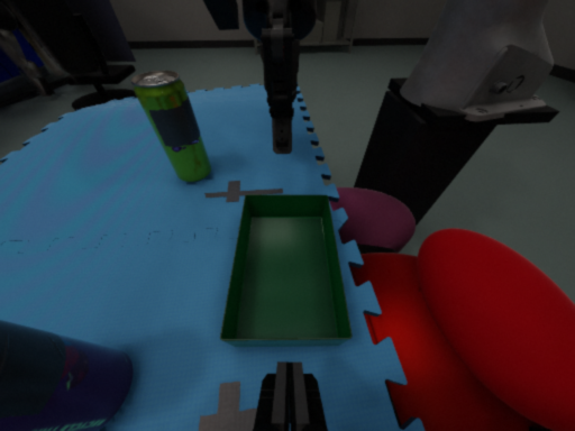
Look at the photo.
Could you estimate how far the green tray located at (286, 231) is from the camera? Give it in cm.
About 27.9 centimetres
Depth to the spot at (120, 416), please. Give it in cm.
About 16.4 centimetres
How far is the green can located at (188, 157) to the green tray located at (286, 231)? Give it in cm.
About 18.4 centimetres
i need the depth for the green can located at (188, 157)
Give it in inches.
About 12.0 inches
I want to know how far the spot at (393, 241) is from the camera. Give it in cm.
About 37.9 centimetres
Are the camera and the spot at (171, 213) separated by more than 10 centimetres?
Yes
